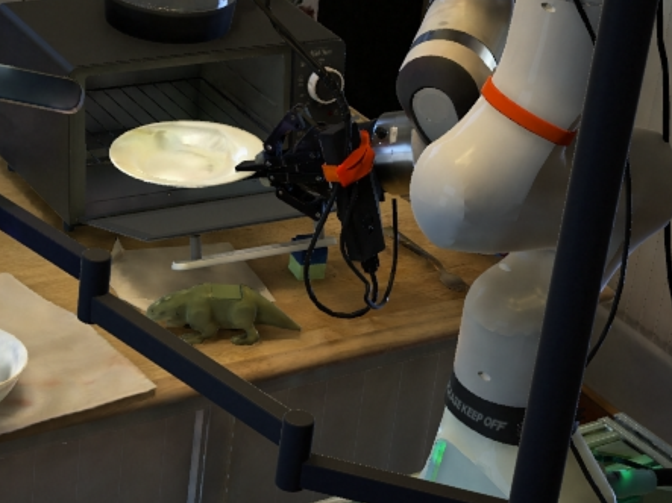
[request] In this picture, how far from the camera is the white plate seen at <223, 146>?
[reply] 2.4 metres
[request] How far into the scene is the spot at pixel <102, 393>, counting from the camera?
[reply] 2.2 metres
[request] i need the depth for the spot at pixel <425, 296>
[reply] 2.4 metres
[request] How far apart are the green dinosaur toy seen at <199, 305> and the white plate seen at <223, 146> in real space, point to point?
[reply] 0.2 metres
